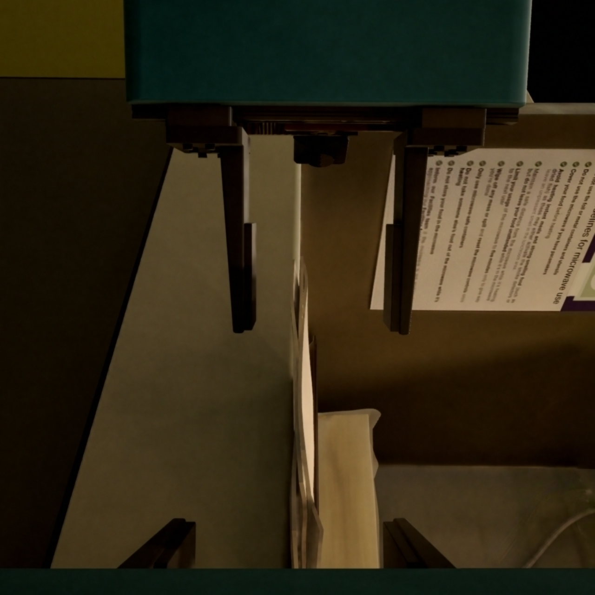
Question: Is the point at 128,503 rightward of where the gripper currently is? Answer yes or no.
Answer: No.

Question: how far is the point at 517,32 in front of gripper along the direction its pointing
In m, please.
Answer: The point at 517,32: 0.009 m.

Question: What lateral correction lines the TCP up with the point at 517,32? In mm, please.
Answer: Maybe 77 mm to the right.

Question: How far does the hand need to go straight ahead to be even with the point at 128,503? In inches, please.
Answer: About 2.8 in.

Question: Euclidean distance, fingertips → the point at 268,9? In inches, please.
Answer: About 6.9 in from the point at 268,9.

